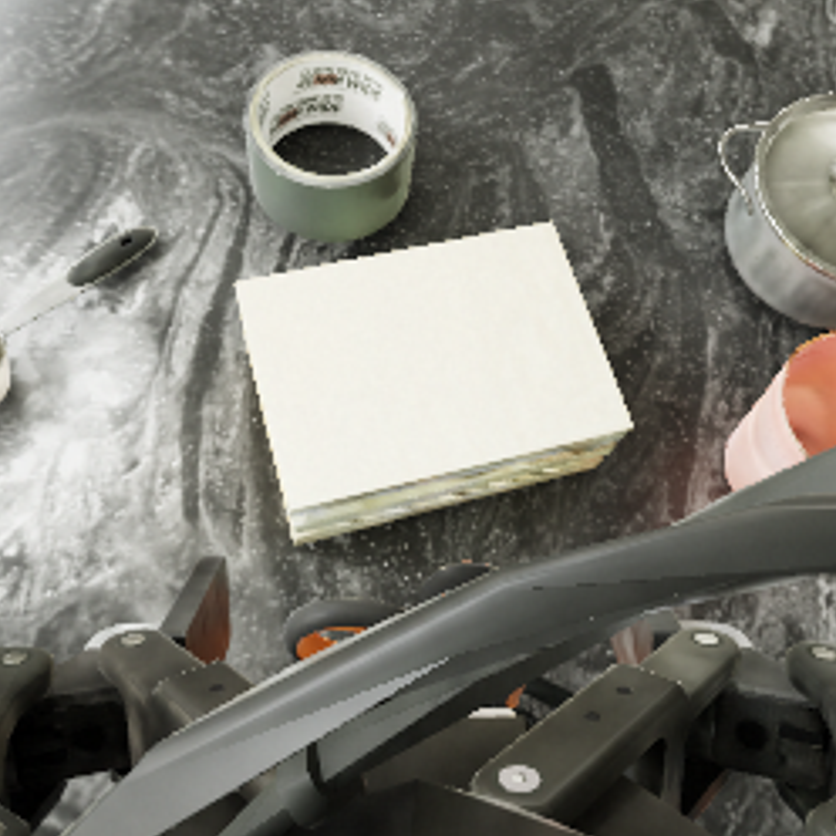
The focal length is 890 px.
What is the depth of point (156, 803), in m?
0.061
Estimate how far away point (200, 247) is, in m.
0.477
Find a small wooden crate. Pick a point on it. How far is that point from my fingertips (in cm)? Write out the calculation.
Where the fingertips would meet: at (421, 577), depth ~ 21.5 cm
Small wooden crate: at (396, 335), depth ~ 40.4 cm
Forward = object depth - fingertip depth = 40.4 - 21.5 = 18.9 cm
Right of the fingertips ~ -1.2 cm
Down from the fingertips ~ -7.8 cm
Total distance = sqrt(forward**2 + right**2 + down**2) = sqrt(18.9**2 + (-1.2)**2 + (-7.8)**2) = 20.5 cm
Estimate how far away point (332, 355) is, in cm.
39.7
